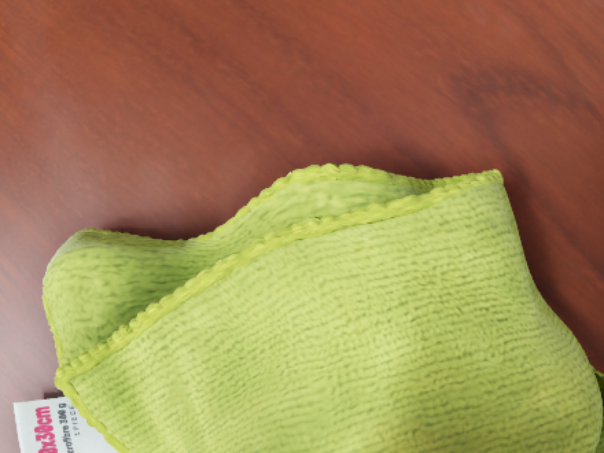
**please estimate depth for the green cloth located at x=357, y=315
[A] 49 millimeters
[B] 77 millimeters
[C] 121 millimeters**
[C]

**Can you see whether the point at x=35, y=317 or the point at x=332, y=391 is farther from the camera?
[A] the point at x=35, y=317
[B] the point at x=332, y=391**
[A]

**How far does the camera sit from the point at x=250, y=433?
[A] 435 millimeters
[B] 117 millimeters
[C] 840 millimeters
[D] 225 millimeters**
[B]

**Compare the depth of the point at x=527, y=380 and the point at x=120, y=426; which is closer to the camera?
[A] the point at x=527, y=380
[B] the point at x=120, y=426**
[A]

